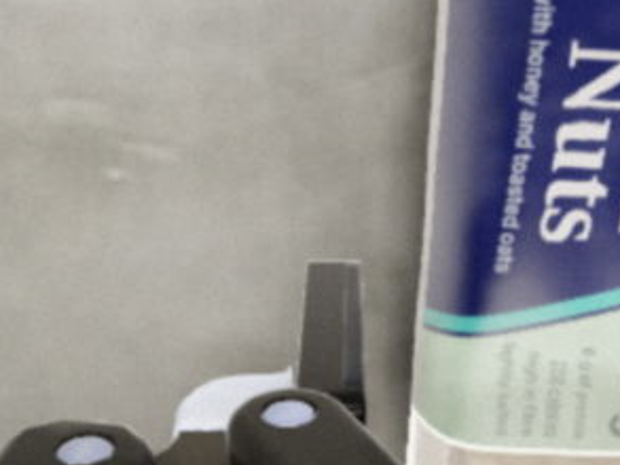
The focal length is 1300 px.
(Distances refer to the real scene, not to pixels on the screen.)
Pixel <405, 197> lies at a distance from pixel <155, 447> of about 5 centimeters.
Pixel <424, 354> appears at a camera distance of 17 centimeters.
Pixel <155, 447> sits 19 centimeters from the camera.
